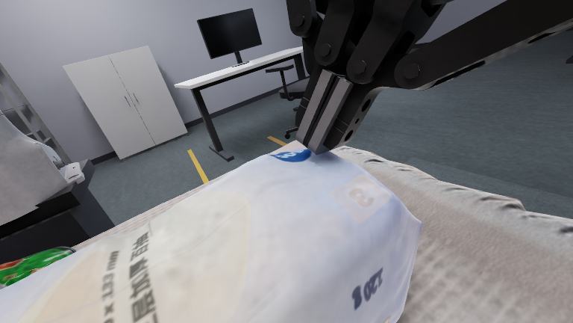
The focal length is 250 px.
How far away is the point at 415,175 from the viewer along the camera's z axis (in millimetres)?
259

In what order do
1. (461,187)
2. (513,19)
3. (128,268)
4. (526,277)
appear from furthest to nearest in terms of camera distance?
(461,187) > (526,277) > (128,268) > (513,19)

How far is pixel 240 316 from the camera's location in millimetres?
67

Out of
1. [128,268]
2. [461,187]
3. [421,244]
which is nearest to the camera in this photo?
[128,268]

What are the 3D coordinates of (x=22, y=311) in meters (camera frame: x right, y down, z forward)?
(-0.087, 0.049, 0.082)

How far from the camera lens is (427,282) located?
0.523 ft

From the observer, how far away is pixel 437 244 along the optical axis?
0.181 metres

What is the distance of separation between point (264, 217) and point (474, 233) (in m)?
0.173

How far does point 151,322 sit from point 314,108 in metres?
0.097

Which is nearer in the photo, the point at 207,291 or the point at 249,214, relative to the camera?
the point at 207,291

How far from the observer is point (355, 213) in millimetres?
85

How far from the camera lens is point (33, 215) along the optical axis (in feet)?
1.282

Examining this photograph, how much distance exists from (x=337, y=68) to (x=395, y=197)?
0.059 m

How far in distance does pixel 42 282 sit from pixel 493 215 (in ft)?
0.887

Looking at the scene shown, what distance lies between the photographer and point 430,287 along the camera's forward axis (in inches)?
6.15

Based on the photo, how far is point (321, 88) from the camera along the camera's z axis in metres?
0.111

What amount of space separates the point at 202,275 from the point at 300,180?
0.175 ft

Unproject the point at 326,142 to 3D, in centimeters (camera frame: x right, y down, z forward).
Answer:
(1.9, -0.9, 11.9)

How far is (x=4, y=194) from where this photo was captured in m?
0.367

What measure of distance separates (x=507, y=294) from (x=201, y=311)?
0.558 feet

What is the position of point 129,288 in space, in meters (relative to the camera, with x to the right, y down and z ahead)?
(-0.051, 0.041, 0.080)

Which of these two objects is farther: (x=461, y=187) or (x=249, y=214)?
(x=461, y=187)

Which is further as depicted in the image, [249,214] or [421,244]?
[421,244]
